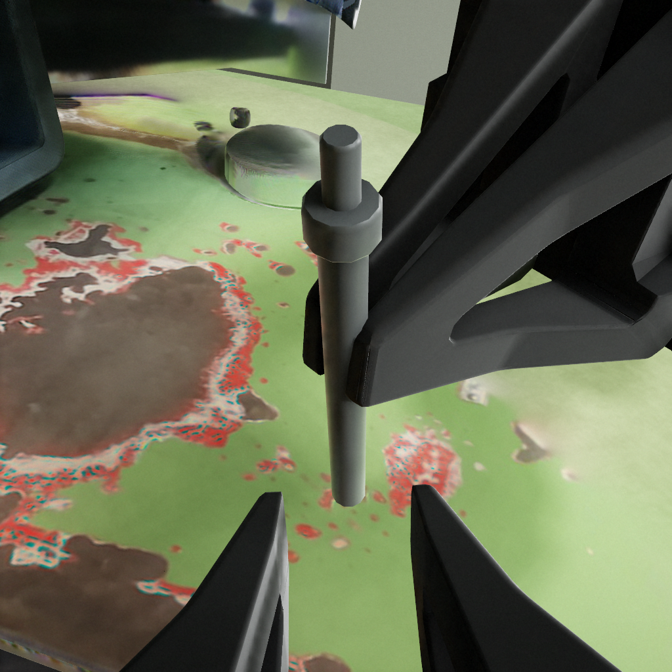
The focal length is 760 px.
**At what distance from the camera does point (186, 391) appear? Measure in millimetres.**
Around 307 mm.

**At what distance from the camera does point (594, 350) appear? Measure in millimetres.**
Around 134 mm.

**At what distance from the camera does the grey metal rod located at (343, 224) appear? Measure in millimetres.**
Around 77 mm.

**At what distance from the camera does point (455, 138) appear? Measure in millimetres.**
Around 104 mm.

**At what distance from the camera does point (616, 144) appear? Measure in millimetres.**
Around 99 mm.

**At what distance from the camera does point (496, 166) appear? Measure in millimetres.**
Around 141 mm.

